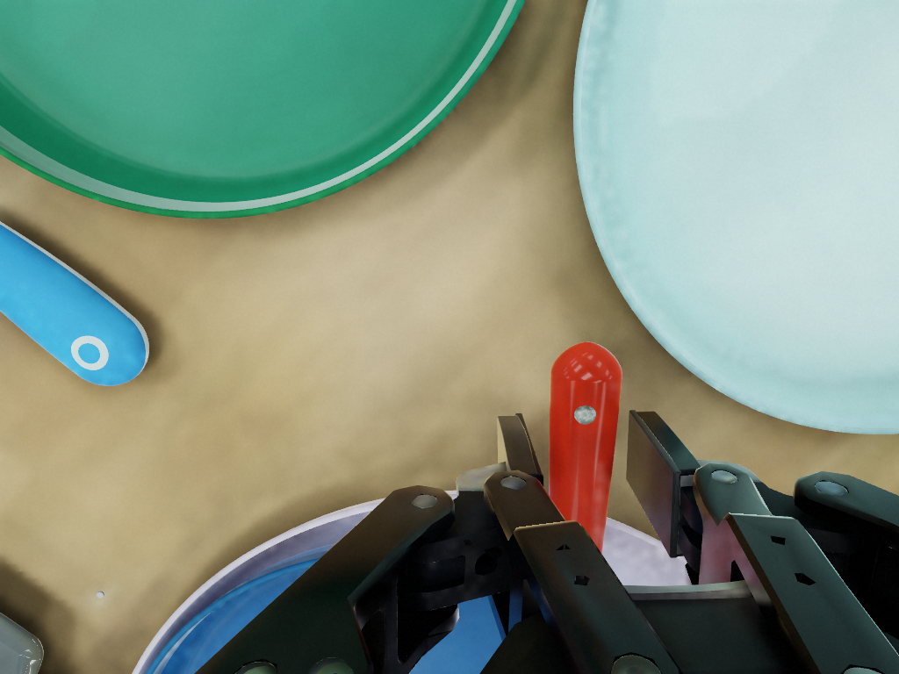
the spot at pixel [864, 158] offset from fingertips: right 8.5 cm, up 7.8 cm, forward 2.4 cm
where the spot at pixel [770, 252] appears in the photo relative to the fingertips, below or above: above
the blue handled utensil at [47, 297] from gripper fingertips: 15.3 cm
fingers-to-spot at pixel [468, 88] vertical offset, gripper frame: up 9.5 cm
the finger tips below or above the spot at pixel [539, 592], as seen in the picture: above
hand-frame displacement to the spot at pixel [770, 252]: right 6.2 cm, up 5.1 cm, forward 2.5 cm
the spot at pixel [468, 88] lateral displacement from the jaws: left 3.0 cm
